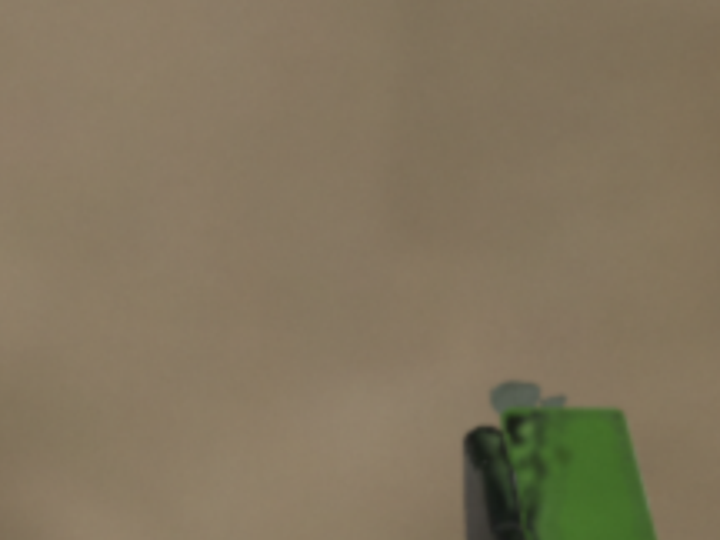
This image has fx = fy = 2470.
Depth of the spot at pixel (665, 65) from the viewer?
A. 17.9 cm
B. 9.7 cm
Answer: A
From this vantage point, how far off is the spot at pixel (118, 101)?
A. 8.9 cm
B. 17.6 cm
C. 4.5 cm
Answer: B
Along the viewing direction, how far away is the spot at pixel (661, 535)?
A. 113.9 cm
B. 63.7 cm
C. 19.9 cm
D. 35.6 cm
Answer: C
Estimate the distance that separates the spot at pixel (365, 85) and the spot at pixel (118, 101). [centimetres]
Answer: 1.8 cm
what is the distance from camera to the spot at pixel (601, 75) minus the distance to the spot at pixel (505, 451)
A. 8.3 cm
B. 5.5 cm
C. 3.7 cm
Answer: C
